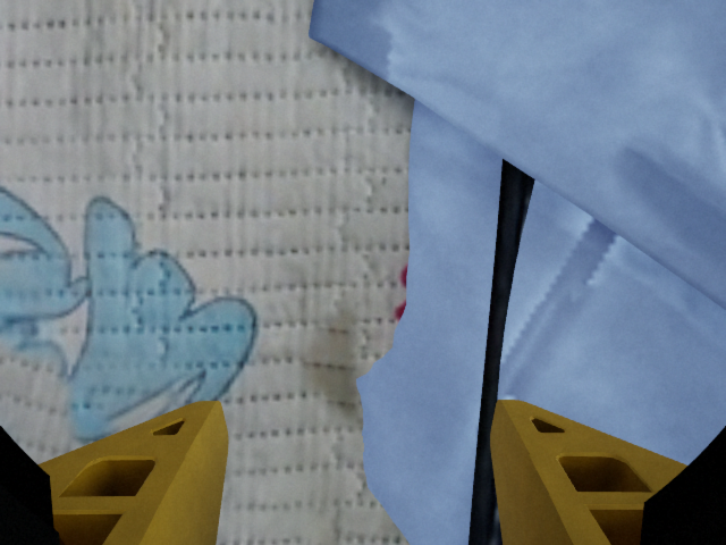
From the viewpoint of this photo, the surface at (562, 49) is 15.0 centimeters away.
A straight line from the surface at (562, 49) to the surface at (559, 209) would be 4.6 centimeters long.
The z-distance from the camera to the surface at (559, 209) is 15.7 centimeters.
The z-distance from the camera to the surface at (695, 477) is 1.5 centimeters.
Between the surface at (119, 474) and the surface at (445, 39), the more distant from the lens is the surface at (445, 39).
The distance between the camera and the surface at (597, 468) comes out to 8.5 centimeters.
